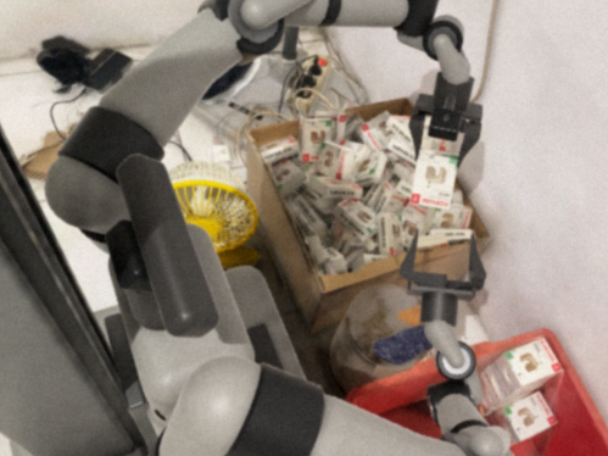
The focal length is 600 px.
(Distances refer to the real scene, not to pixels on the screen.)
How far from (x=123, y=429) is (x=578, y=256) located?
752 millimetres

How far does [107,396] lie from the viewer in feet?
2.240

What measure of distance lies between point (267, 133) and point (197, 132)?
11.72 inches

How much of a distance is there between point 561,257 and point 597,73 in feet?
1.079

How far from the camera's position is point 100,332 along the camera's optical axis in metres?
0.703

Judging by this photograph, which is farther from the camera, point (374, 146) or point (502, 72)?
point (374, 146)

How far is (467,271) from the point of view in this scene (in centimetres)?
135.2

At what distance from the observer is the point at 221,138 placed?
1.548m

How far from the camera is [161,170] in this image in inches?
22.45

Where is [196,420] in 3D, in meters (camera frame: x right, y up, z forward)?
(-0.086, -0.155, 0.495)

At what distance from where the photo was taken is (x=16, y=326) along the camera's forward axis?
46.0 centimetres

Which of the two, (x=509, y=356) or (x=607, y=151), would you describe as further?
(x=509, y=356)

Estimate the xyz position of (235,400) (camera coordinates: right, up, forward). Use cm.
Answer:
(-5.5, -13.9, 49.3)

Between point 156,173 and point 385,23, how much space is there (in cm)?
43.2

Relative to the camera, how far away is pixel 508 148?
3.627ft

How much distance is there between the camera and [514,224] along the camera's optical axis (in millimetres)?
1142

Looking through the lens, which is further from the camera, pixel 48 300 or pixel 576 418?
pixel 576 418
